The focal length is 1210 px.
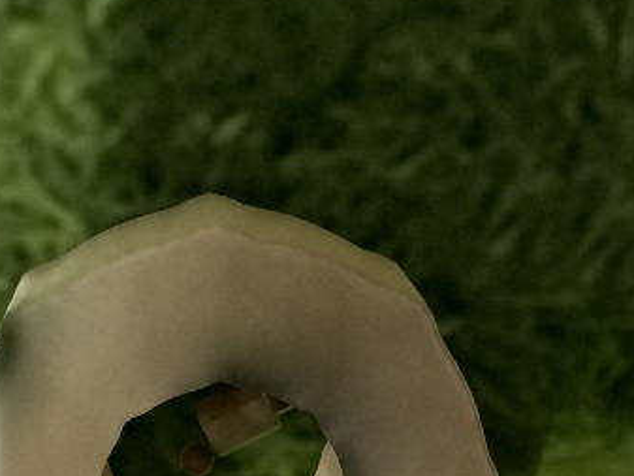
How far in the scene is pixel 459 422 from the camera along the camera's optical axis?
0.126 metres

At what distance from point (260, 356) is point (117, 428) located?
0.016 m

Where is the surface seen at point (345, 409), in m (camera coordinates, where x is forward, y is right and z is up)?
(0.125, 0.003, -0.018)

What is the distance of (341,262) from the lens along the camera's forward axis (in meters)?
0.122

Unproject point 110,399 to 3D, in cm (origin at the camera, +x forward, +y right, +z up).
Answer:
(12.1, -2.1, -1.6)

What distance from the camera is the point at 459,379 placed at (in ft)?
0.413

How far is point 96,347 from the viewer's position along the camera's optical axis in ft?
0.393

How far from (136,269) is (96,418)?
16 mm

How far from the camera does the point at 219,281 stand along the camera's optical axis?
0.120 meters

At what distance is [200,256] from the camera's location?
0.391ft

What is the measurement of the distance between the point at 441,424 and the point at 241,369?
22 mm

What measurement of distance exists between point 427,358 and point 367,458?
0.012m

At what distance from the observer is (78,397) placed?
0.121m

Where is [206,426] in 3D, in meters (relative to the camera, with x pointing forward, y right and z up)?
(0.135, -0.012, -0.021)

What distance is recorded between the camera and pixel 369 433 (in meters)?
0.126

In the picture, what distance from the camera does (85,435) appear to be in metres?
0.122
